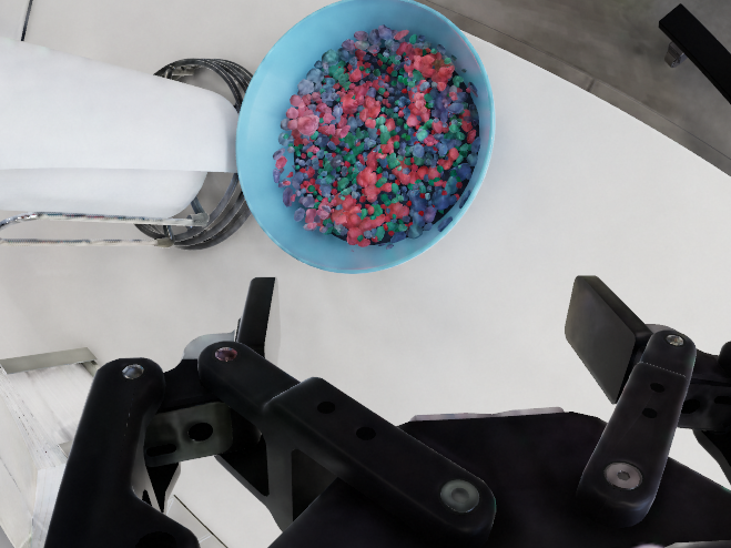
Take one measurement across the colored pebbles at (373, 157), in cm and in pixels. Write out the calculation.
True size: about 14.3 cm
Opposite edges: (346, 241), (413, 34)
Apparent size = sqrt((413 - 346)^2 + (241 - 34)^2) = 218 px
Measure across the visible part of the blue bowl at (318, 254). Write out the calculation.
True size: about 17.8 cm
Opposite edges: (301, 261), (429, 6)
Apparent size = sqrt((429 - 301)^2 + (261 - 6)^2) = 285 px
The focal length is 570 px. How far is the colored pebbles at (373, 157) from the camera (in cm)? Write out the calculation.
Depth = focal length * true size / apparent size = 570 * 14.3 / 218 = 37.4 cm
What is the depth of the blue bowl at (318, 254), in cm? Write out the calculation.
Depth = focal length * true size / apparent size = 570 * 17.8 / 285 = 35.6 cm
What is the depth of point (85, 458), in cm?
8.0
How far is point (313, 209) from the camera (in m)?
0.383
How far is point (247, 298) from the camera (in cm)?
13.8
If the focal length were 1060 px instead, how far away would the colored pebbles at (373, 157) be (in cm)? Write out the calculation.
Depth = focal length * true size / apparent size = 1060 * 14.3 / 218 = 69.5 cm
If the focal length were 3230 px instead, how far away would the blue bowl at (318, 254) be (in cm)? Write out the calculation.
Depth = focal length * true size / apparent size = 3230 * 17.8 / 285 = 201.7 cm
